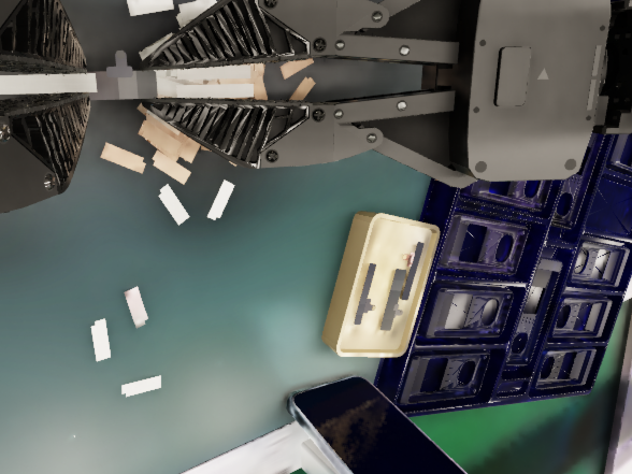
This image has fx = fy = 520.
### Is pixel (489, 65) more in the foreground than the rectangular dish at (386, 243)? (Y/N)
Y

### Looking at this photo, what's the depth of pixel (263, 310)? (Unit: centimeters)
roughly 32.8 centimeters

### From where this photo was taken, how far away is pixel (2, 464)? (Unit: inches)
roughly 9.7 inches

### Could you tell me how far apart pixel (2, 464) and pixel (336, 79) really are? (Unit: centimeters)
roughly 28.3 centimeters

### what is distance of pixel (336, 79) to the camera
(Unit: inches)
roughly 12.6 inches

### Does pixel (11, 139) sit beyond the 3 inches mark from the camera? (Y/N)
Y

